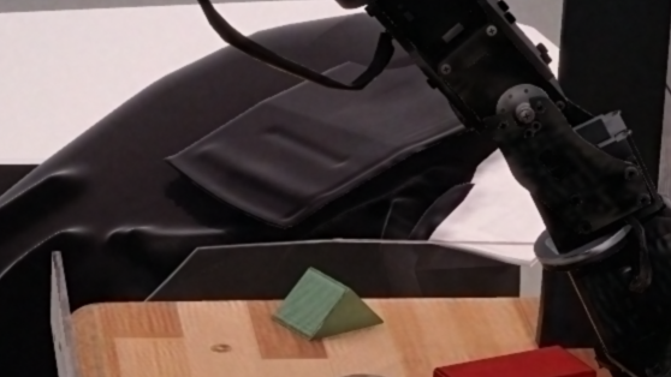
> distance camera the green triangular block at pixel x=343, y=311
A rough figure will do. Tell me briefly.
Somewhere near 1.7 metres.
> Length of the straight line joining point x=266, y=70 and point x=241, y=313? A rough figure will do. Tell me briefly.
Approximately 0.4 metres.
> How far apart are point x=76, y=22 and the green triangular block at pixel x=343, y=311 in real space, point to point? A rough figure will do. Tell me briefly.
Just about 0.6 metres.
> What distance is point x=627, y=209 from the camera at? A rough figure will do. Tell me briefly.
1.5 metres or so.
> How far back from the lens is point x=499, y=369? A rough figure will do. Tell me briefly.
1.6 metres.
> In the actual world, point x=140, y=35 is how far from point x=627, y=209? A rough figure will do. Tell me briefly.
Straight line: 0.8 metres.
